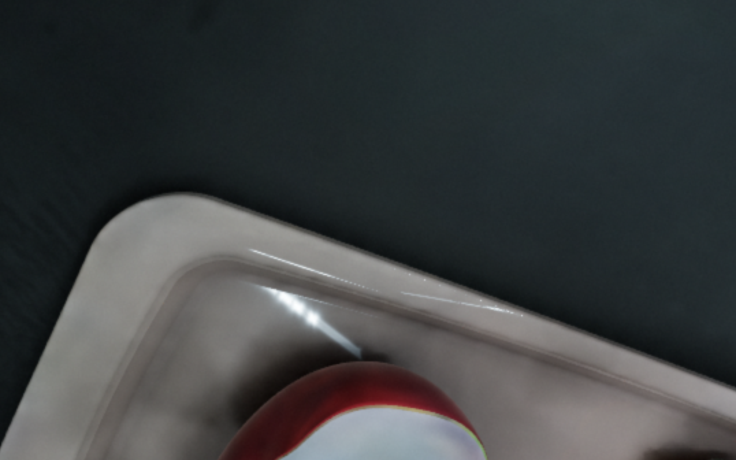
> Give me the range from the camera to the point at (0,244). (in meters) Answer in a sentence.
Relative to the camera, the point at (0,244) sits at a depth of 0.110m.
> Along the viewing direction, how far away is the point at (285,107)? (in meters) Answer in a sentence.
The distance from the camera to the point at (285,107) is 0.103m.
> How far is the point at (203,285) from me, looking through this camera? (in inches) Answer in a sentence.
The point at (203,285) has a depth from the camera of 4.3in.
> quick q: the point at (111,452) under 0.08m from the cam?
No
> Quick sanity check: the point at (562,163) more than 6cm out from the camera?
Yes
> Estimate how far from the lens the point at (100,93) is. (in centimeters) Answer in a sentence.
The camera sees the point at (100,93) at a depth of 10.2cm.
